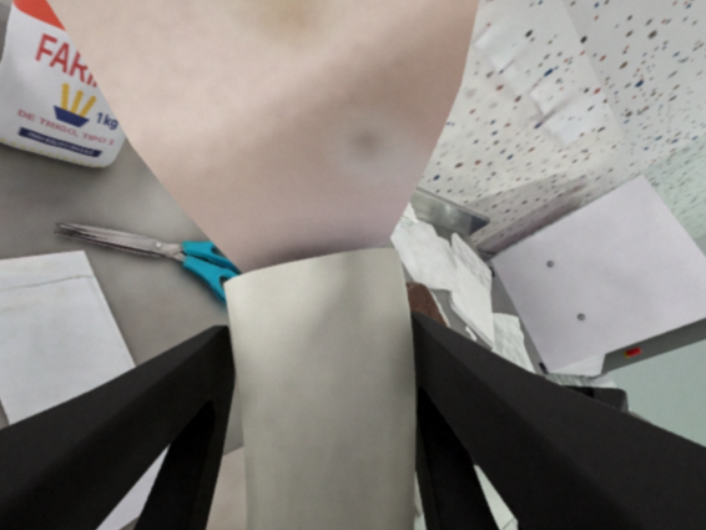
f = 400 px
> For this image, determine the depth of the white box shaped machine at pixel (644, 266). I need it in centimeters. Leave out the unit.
117.7
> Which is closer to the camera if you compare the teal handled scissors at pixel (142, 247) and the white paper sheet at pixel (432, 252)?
teal handled scissors
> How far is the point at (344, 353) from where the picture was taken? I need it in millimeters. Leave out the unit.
62
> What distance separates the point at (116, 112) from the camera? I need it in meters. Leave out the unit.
0.077
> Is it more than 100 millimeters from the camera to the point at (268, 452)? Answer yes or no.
no
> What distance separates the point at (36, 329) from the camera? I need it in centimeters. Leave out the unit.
31.1
